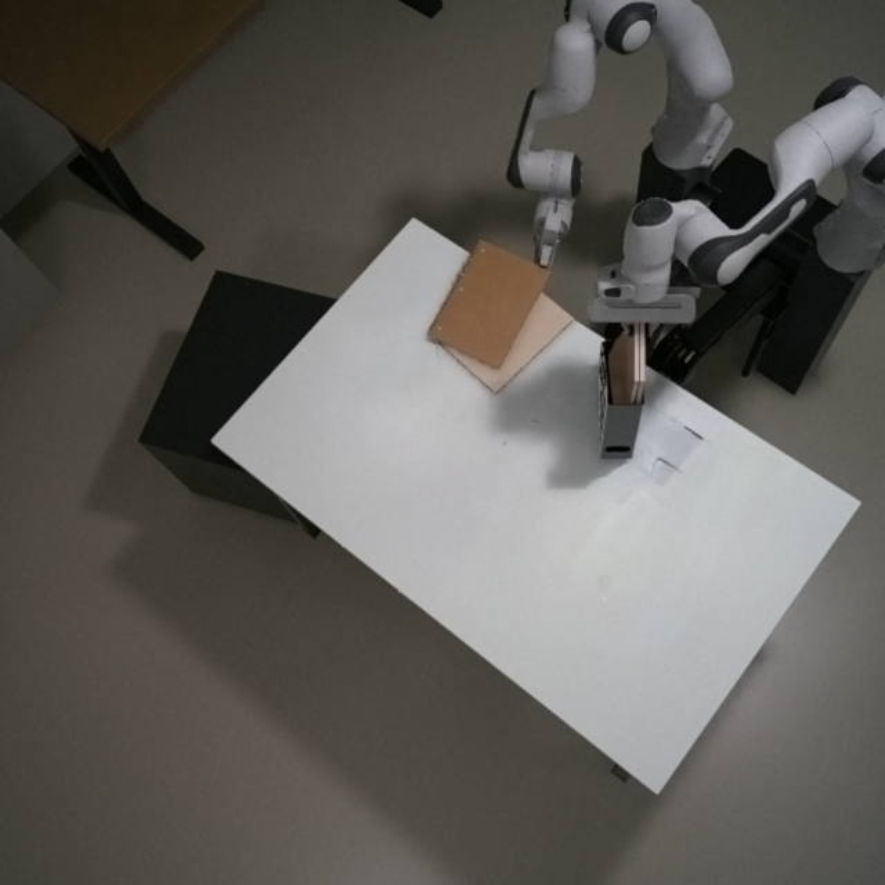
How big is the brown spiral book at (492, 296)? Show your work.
True size ≈ 26.8 cm
Edges: (462, 352), (515, 254)
Size in pixels = √((515 - 462)² + (352 - 254)²) = 111 px
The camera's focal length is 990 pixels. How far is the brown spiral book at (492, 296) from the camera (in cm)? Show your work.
Depth = focal length × true size / size in pixels = 990 × 26.8 / 111 = 239.0 cm
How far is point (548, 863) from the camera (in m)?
2.609
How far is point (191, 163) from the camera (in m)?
3.580
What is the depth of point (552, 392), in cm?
229.6
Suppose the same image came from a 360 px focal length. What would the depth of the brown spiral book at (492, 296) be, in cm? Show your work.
Depth = focal length × true size / size in pixels = 360 × 26.8 / 111 = 86.9 cm
